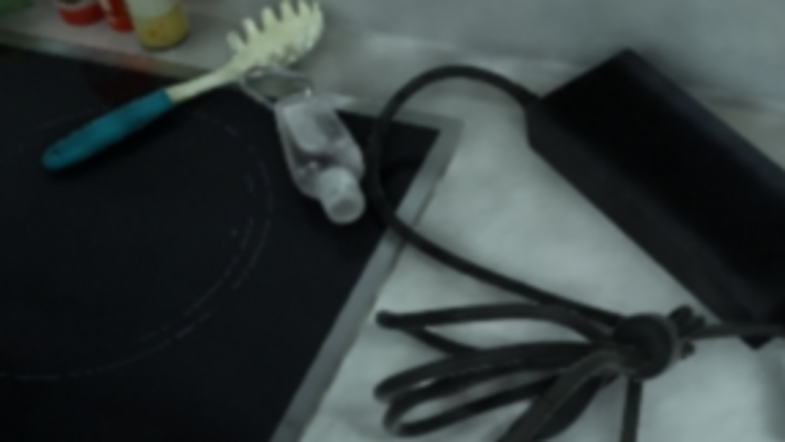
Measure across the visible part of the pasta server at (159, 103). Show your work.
Actual span ≈ 16.7 cm
Endpoints: (49, 167), (320, 12)
Apparent span = √((320 − 49)² + (167 − 12)²) = 312 px
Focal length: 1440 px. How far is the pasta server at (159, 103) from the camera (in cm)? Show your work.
Depth = focal length × actual span ÷ apparent span = 1440 × 16.7 ÷ 312 = 77.1 cm
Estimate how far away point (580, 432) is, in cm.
60.1
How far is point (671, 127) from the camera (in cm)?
68.6
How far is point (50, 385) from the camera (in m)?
0.637
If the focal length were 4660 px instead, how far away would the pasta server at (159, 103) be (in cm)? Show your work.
Depth = focal length × actual span ÷ apparent span = 4660 × 16.7 ÷ 312 = 249.4 cm
